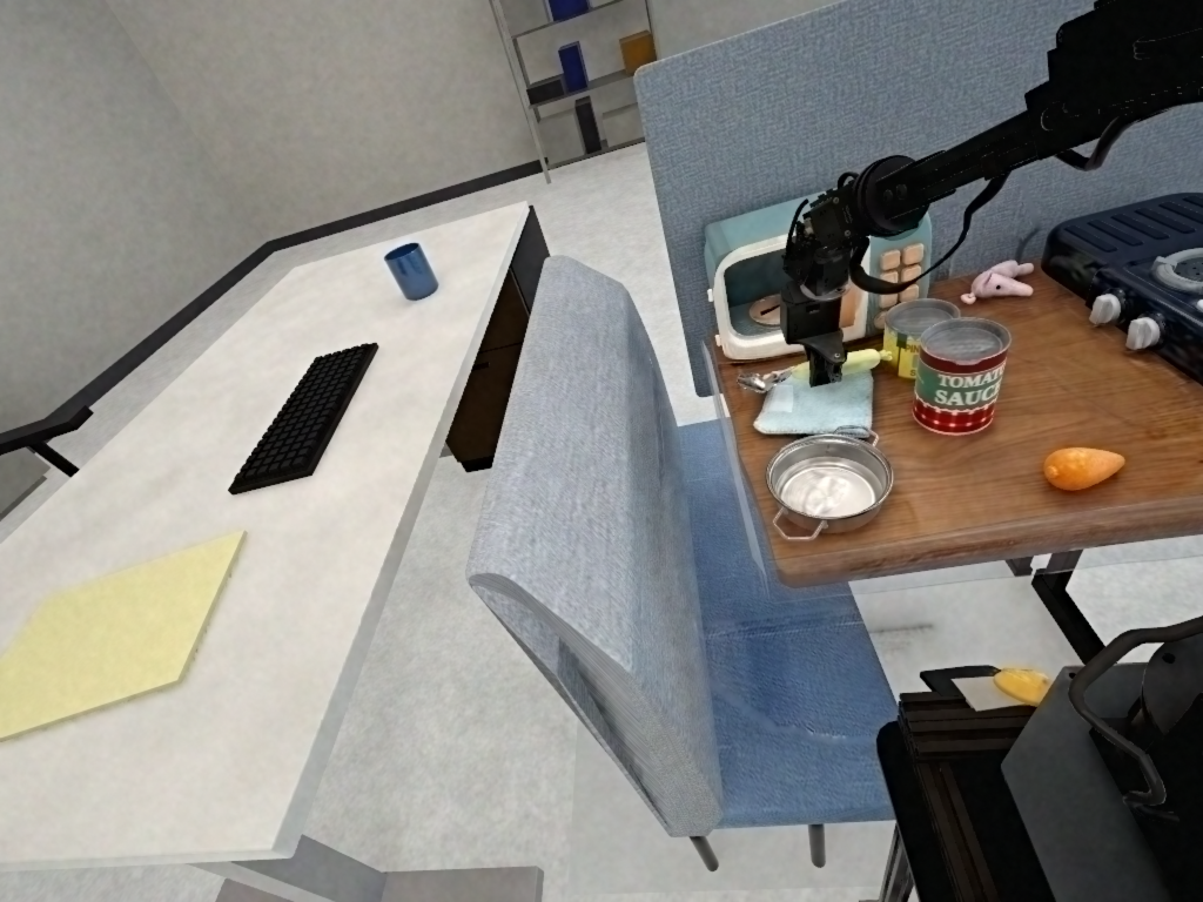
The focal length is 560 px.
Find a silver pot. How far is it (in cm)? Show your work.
Position in the image: (828, 498)
Opposite edges: (774, 498), (891, 465)
Size in the image = sqrt((891 - 774)^2 + (498 - 465)^2) = 122 px
Real size ≈ 10.0 cm
Depth = focal length * real size / size in the image = 560 * 10.0 / 122 = 45.9 cm
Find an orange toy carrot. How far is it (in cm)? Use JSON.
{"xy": [1073, 462], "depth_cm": 42.0}
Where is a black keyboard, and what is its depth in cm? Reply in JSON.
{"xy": [309, 414], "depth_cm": 88.9}
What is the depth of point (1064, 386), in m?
0.516
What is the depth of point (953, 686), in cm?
39.2
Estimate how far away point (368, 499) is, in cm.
70.7
